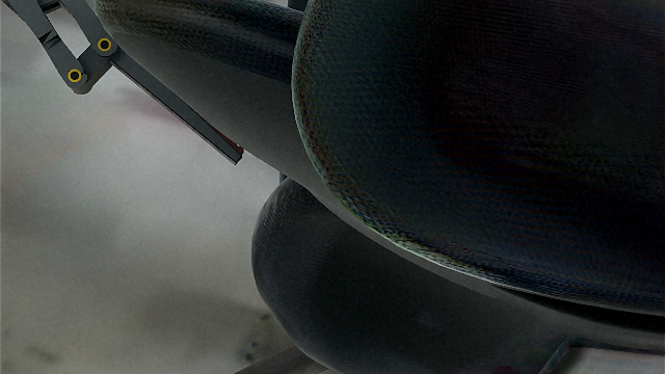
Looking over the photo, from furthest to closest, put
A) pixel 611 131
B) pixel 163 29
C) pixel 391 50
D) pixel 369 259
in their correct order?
pixel 369 259, pixel 163 29, pixel 391 50, pixel 611 131

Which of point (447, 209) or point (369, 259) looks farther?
point (369, 259)

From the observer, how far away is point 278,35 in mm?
471

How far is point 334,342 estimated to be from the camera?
971mm

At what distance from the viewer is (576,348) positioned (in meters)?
0.808

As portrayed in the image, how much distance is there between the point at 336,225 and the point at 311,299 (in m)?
0.115

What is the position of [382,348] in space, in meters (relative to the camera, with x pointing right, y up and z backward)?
(0.035, -0.111, -0.948)

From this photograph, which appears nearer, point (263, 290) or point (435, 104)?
point (435, 104)

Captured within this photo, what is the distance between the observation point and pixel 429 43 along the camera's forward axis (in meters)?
0.391

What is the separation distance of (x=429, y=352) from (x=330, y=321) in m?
0.072

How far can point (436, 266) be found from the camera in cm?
76.9

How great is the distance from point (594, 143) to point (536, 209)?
1.22 inches

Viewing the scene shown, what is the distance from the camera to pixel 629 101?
0.365 m

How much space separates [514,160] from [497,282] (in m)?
0.043

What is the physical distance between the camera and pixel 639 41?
1.115 feet

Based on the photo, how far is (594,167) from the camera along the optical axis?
38.7cm

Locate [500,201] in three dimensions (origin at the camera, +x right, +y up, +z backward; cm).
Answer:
(4.9, -0.4, -40.7)

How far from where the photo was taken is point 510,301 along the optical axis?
0.788m

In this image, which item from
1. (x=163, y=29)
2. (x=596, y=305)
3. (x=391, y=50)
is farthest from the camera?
(x=596, y=305)

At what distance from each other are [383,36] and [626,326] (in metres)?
0.384

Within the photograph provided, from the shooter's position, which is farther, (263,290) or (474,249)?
(263,290)

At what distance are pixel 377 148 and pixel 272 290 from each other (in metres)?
0.570

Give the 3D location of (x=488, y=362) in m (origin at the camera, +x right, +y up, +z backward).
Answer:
(0.104, -0.117, -0.920)
